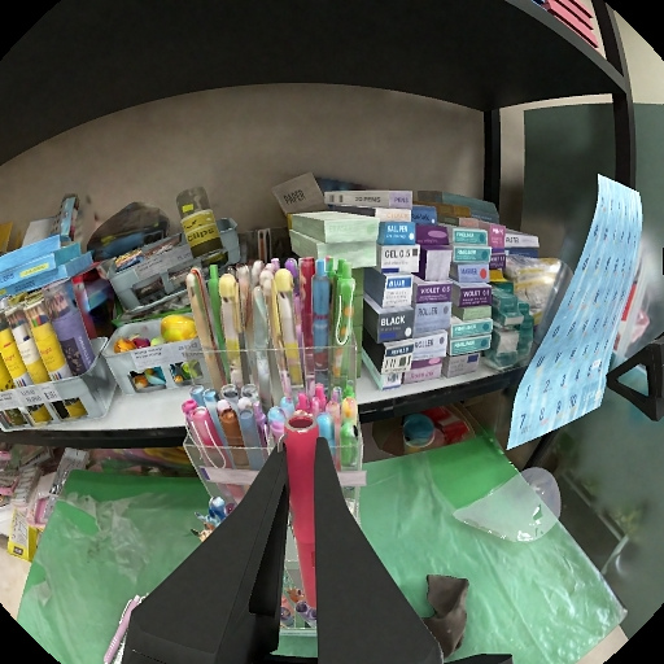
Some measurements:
[request] What is the distance between the camera and the grey container near (121, 283)? Use a full sentence.
[reply] The estimated depth of the grey container near (121, 283) from the camera is 0.431m.
[request] Looking at this photo, what's the depth of the spot at pixel (222, 260)? Use a full sentence.
[reply] From the lens, the spot at pixel (222, 260) is about 0.535m away.
[request] I'm wondering how far the grey container near (121, 283) is from the spot at pixel (549, 138). Use a full sentence.
[reply] The segment joining the spot at pixel (549, 138) and the grey container near (121, 283) has a length of 1.109m.
[request] Work out which of the spot at pixel (283, 241) and the spot at pixel (416, 319) is closer to the camera. Use a full sentence.
[reply] Between the spot at pixel (283, 241) and the spot at pixel (416, 319), the one closer to the camera is the spot at pixel (416, 319).
[request] In three-dimensional space, how far apart are the spot at pixel (550, 314) and the spot at pixel (241, 195)? Reply in plain English.
[reply] Straight-line distance, the spot at pixel (550, 314) to the spot at pixel (241, 195): 0.787m.
